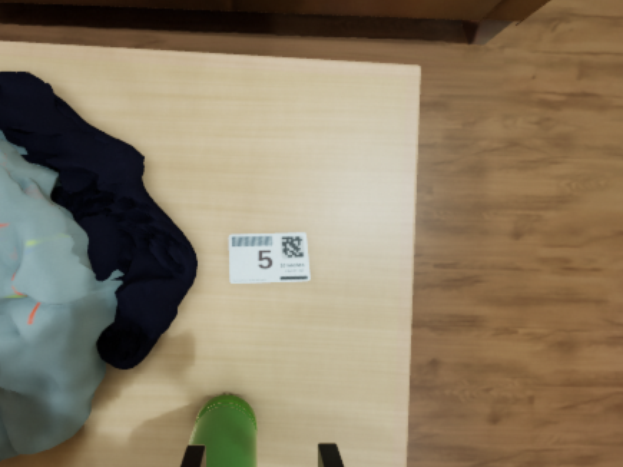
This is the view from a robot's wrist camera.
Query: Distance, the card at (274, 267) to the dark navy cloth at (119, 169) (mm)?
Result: 189
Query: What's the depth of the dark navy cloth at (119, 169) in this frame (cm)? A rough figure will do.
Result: 26
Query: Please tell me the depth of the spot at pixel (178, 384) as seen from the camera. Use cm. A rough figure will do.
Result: 30
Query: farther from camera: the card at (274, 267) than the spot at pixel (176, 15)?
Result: No
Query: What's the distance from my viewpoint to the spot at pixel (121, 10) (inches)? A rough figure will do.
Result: 26
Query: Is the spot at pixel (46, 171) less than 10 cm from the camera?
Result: No
